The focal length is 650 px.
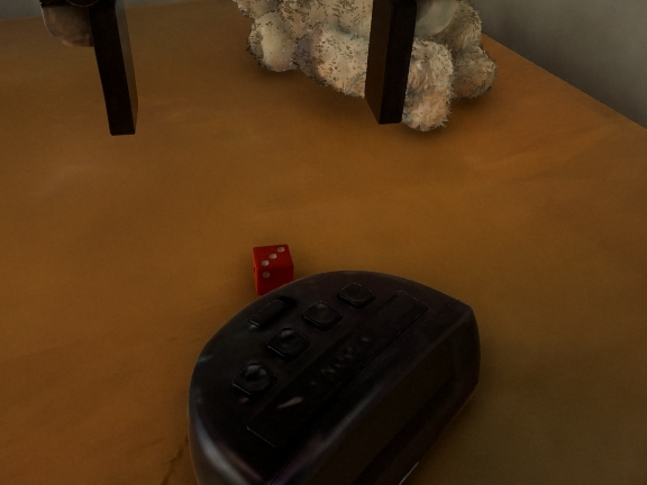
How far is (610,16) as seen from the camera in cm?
45.7

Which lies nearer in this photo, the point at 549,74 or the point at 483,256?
the point at 483,256

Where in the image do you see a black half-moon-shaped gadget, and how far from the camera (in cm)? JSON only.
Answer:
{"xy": [383, 372], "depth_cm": 17.3}

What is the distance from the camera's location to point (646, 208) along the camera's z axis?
1.038ft

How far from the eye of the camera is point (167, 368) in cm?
22.3

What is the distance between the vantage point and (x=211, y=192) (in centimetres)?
30.9

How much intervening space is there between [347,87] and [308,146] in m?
0.04

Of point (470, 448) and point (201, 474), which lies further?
point (470, 448)

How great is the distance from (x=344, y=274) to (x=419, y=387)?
1.70 inches

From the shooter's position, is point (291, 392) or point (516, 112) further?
point (516, 112)

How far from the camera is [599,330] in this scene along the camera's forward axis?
0.25 m

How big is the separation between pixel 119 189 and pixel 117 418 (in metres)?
0.14

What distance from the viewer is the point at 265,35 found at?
1.333 feet

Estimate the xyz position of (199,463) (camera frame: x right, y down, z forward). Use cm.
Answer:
(-3.1, 5.5, 16.0)

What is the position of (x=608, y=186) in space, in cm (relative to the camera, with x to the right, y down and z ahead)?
(14.4, -2.8, 33.0)

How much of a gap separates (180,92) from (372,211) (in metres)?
0.16

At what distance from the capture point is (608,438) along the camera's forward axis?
210 mm

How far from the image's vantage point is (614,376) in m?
0.23
